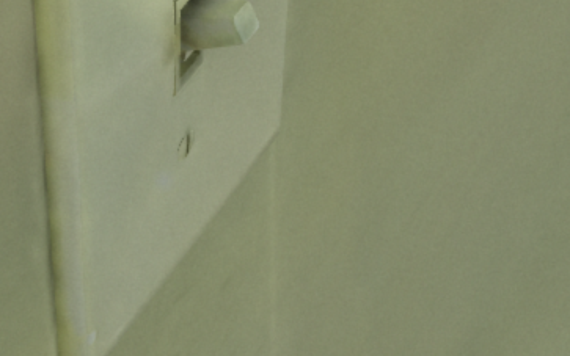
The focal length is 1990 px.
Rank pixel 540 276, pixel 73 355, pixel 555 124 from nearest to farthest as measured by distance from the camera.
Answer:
pixel 73 355 → pixel 555 124 → pixel 540 276

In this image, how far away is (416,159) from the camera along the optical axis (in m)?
0.568

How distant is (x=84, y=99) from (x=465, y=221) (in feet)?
1.136

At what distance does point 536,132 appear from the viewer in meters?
0.707

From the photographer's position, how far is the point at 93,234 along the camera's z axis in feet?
1.161

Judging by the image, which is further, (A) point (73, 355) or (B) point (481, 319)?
(B) point (481, 319)

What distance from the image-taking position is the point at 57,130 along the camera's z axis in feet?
1.083

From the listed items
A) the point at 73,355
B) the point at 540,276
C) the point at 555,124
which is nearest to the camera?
the point at 73,355

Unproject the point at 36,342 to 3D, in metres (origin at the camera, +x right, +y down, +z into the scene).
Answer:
(-0.046, 0.030, 0.365)

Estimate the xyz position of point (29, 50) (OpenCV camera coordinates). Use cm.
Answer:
(-4.1, -2.0, 31.5)

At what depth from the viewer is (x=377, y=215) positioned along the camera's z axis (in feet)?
1.813

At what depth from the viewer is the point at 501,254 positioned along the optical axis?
29.07 inches

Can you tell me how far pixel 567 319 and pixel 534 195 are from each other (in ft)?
0.697

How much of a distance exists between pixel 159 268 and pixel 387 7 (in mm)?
118

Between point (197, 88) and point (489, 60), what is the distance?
0.238 m

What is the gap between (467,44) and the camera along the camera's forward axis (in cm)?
56.8

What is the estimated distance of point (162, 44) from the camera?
0.350 meters

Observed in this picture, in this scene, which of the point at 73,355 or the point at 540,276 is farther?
the point at 540,276

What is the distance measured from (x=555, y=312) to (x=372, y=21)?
0.454 meters

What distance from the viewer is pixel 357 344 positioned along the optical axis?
59.0cm

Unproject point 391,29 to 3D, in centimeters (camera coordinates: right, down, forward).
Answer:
(2.6, -3.7, 49.4)

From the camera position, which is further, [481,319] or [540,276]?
[540,276]

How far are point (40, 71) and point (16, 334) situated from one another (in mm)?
57
